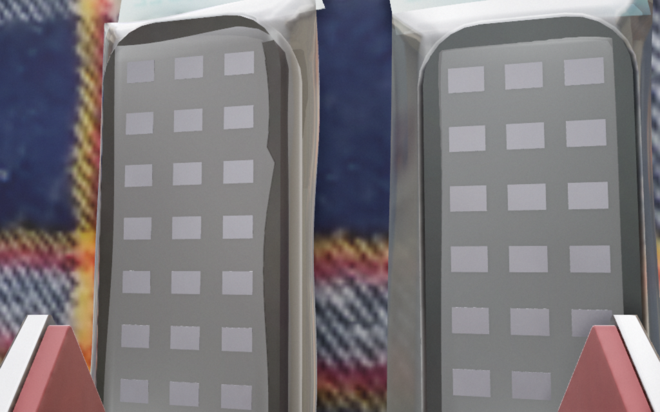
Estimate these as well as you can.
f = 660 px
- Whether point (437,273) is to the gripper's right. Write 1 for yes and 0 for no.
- 1
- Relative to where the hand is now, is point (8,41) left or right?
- left
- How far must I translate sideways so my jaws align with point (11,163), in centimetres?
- 9.1 centimetres to the left
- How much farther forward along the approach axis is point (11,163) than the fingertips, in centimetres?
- around 9.0 centimetres
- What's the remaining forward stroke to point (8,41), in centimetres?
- around 11.5 centimetres
